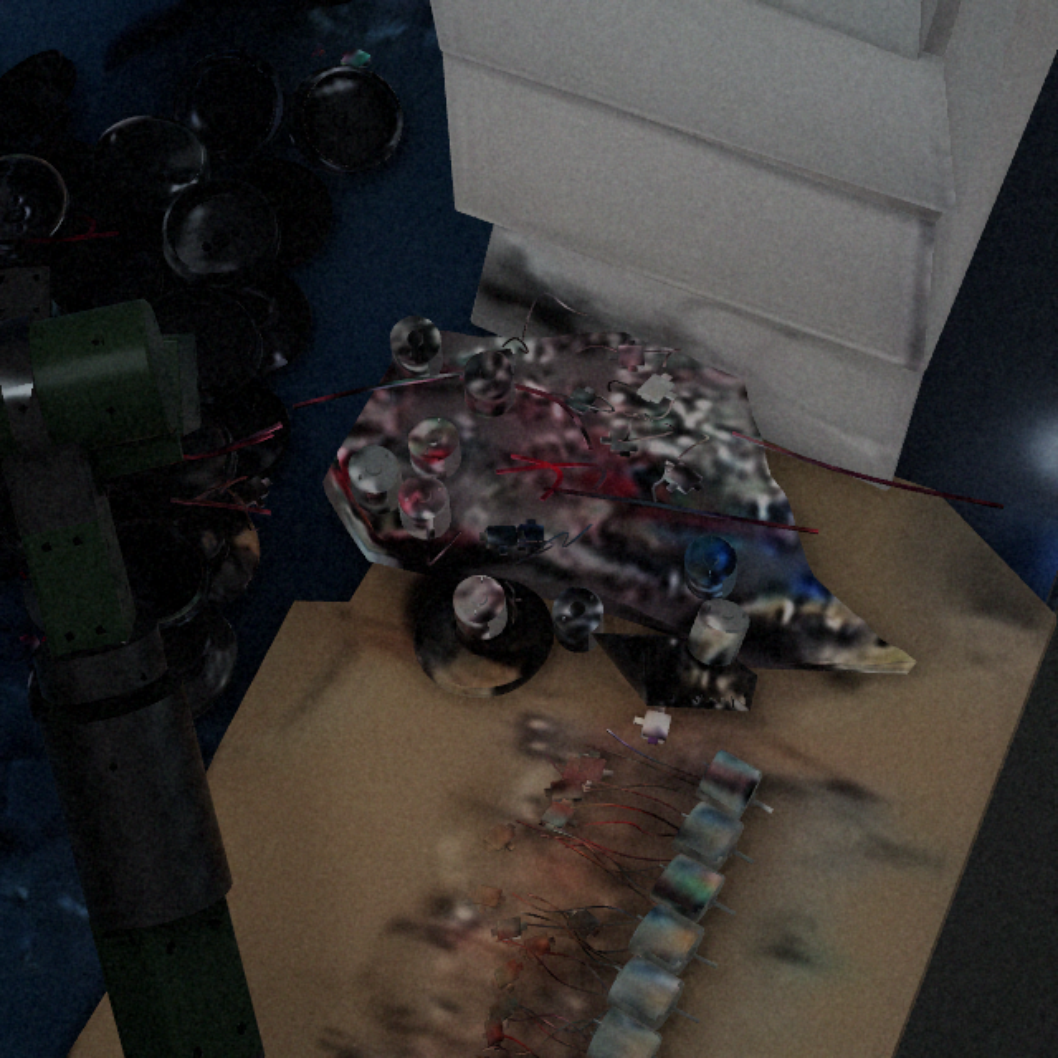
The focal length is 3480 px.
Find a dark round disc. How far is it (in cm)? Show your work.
Location: (230, 126)
Endpoints: (196, 62), (271, 143)
Size in the image = √((271 - 196)² + (143 - 62)²) = 110 px
Physical size ≈ 5.6 cm
Distance = focal length × physical size / size in the image = 3480 × 5.6 / 110 = 177.2 cm
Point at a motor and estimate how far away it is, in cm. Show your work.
Location: (711, 620)
Endpoints: (705, 663), (730, 601)
Size in the image = √((730 - 705)² + (663 - 601)²) = 67 px
Physical size ≈ 3.2 cm
Distance = focal length × physical size / size in the image = 3480 × 3.2 / 67 = 166.2 cm
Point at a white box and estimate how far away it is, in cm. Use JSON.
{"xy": [602, 204], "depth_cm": 156.2}
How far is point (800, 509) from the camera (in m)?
1.678
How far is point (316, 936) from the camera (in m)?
1.596
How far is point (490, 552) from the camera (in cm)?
165.2
